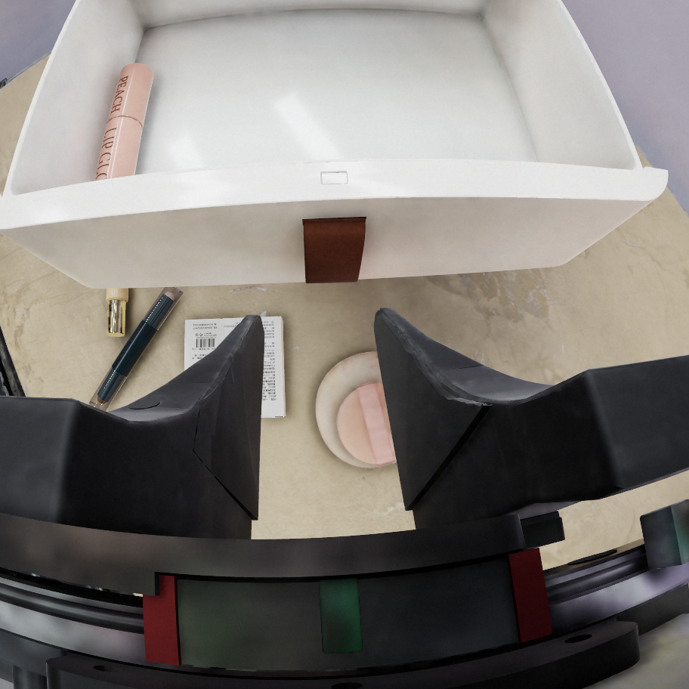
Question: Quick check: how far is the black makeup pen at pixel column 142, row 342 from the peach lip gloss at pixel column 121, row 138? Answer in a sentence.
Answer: The 3D distance between the black makeup pen at pixel column 142, row 342 and the peach lip gloss at pixel column 121, row 138 comes to 7in.

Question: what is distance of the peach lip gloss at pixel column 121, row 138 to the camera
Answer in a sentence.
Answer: The picture puts the peach lip gloss at pixel column 121, row 138 at a depth of 7in.

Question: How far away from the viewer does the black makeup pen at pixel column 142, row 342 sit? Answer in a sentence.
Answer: The distance between the lens and the black makeup pen at pixel column 142, row 342 is 13in.

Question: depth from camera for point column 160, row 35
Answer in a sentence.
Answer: The camera sees point column 160, row 35 at a depth of 8in.

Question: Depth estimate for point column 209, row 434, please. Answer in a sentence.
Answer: The camera is separated from point column 209, row 434 by 3in.

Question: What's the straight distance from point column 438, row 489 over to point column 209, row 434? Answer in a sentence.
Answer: Taking depth into account, point column 438, row 489 and point column 209, row 434 are 2in apart.

